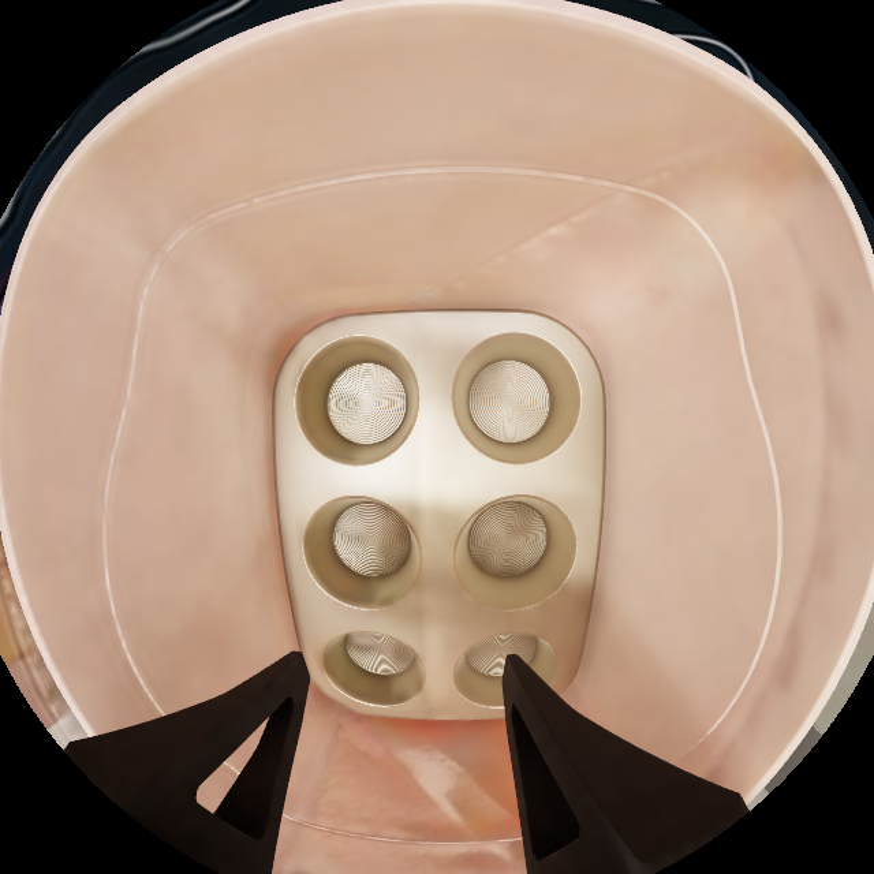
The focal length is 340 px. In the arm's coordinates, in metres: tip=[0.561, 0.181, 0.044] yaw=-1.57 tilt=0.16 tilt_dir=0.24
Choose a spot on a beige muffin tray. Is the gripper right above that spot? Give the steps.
Beige muffin tray: pixel (492, 419)
Spot straight below the gripper: (422, 566)
Gap right in the picture ~ 0.038 m
Gap up in the picture ~ 0.077 m
Picture right, in the arm's axes = (cos(yaw), sin(yaw)) = (cos(-1.57), sin(-1.57)) = (0.001, -1.000)
Picture up, in the arm's axes = (-sin(yaw), cos(yaw)) = (1.000, 0.001)
Move = gap right * picture right + gap up * picture up = 0.038 * (0.001, -1.000) + 0.077 * (1.000, 0.001) = (0.077, -0.038) m
Goal = tip + move = (0.561, 0.181) + (0.077, -0.038) = (0.638, 0.143) m
Distance to move = sqrt(0.077**2 + (-0.038)**2) = 0.086 m
Lined up (within 0.02 m)? 0.086 >= 0.02, so no
